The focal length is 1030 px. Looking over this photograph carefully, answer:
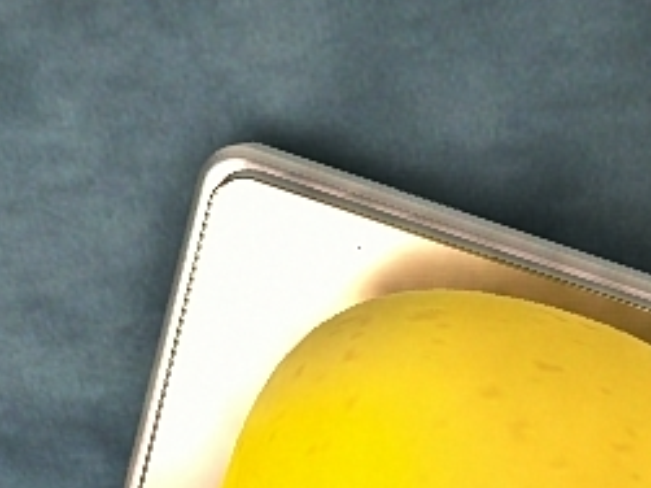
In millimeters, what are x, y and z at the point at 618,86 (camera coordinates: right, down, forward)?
(43, -23, 148)

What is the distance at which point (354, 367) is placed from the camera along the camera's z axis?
0.108 m

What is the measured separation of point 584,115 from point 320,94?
0.128 feet

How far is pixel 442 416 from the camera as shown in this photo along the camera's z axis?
10.0cm

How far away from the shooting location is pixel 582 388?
10.3 centimetres

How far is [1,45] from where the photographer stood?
0.161 m

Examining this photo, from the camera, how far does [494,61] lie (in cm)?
15.0

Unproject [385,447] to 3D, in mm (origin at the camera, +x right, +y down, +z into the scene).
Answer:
(6, 20, 99)

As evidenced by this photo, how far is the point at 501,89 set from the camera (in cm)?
15.1

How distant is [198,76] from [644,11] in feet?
0.214

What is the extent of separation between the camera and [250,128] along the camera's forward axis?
159 millimetres

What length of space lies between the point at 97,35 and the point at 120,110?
0.011 metres

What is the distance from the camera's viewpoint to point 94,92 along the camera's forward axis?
6.36 inches

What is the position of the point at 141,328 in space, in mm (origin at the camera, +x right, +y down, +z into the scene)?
(-29, 14, 173)

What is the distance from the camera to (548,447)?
0.096 m
